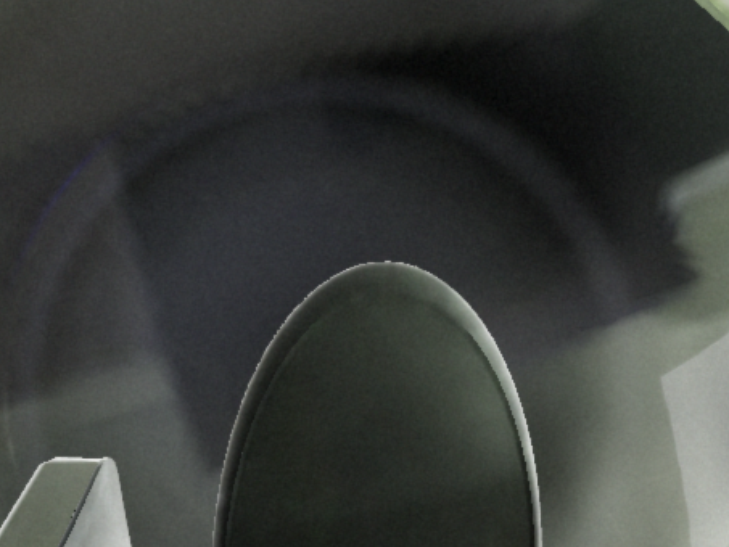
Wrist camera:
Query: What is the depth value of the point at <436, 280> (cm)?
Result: 7.1 cm.
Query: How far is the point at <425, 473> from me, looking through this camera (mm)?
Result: 67 mm.
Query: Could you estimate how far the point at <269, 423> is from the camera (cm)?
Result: 6.7 cm.
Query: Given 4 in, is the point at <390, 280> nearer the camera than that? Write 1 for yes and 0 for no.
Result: 1
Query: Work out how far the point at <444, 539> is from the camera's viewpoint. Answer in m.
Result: 0.066 m.
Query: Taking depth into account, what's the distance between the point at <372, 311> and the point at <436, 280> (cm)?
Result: 0.8 cm.
